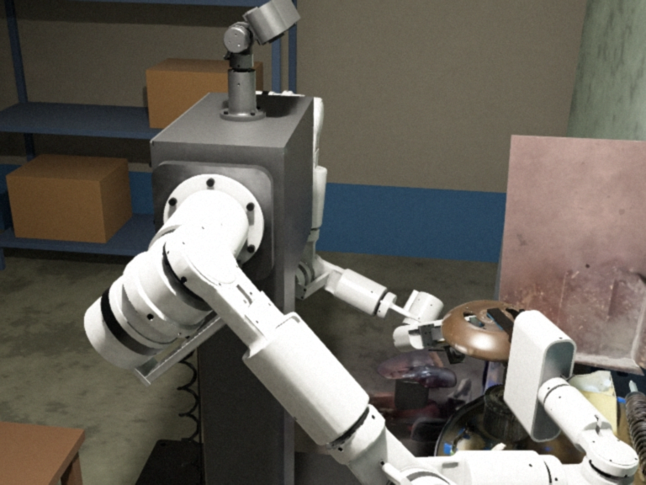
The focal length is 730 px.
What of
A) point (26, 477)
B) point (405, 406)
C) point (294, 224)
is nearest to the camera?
point (294, 224)

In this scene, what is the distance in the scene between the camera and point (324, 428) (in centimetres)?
72.8

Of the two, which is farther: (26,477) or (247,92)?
(26,477)

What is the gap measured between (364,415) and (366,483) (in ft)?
0.23

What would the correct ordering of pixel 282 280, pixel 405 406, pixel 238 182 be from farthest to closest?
pixel 405 406
pixel 282 280
pixel 238 182

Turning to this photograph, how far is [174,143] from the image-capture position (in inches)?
37.43

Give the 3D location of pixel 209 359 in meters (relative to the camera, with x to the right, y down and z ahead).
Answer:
(-0.181, 0.188, 1.175)

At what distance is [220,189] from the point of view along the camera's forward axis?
0.92 m

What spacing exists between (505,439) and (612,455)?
59.6cm

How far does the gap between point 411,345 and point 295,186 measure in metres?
0.41

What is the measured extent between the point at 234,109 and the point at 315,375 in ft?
1.58

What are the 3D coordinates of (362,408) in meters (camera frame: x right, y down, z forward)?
(0.040, 0.167, 0.738)

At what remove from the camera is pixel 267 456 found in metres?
1.24

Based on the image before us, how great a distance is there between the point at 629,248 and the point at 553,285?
18.0 cm

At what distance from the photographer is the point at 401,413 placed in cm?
223.0

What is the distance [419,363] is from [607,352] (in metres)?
0.58

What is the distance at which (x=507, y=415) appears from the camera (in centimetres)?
141.4

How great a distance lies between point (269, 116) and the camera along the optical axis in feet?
3.55

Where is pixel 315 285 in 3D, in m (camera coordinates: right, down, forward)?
(-0.015, 0.090, 1.528)

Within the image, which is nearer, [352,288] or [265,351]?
[265,351]

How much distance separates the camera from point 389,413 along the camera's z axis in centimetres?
224.2

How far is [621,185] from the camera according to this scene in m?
1.57

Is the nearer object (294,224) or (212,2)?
(294,224)
